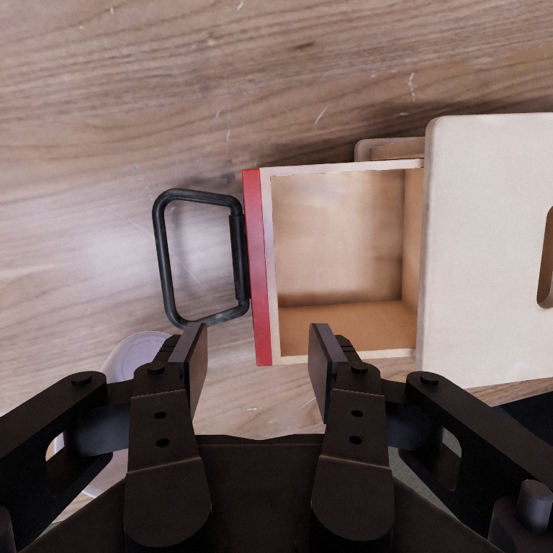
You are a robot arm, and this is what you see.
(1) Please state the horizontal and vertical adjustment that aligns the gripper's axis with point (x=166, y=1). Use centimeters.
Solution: 5.7 centimetres left, 17.8 centimetres up
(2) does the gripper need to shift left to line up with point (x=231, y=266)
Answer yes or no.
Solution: Yes
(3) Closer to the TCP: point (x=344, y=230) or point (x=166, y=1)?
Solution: Point (x=344, y=230)
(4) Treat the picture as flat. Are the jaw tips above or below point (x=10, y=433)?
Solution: Above
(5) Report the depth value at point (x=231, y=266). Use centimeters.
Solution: Approx. 29.9 centimetres
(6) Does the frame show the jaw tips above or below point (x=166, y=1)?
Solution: Below
